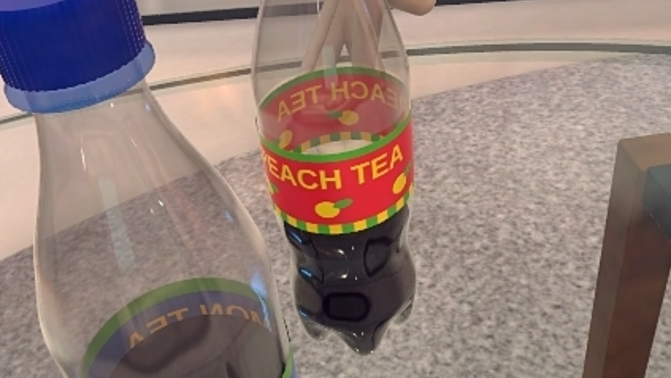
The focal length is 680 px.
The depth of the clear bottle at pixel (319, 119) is twenty-four centimetres.
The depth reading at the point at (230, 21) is one hundred sixty-one centimetres.
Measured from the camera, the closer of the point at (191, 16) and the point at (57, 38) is the point at (57, 38).
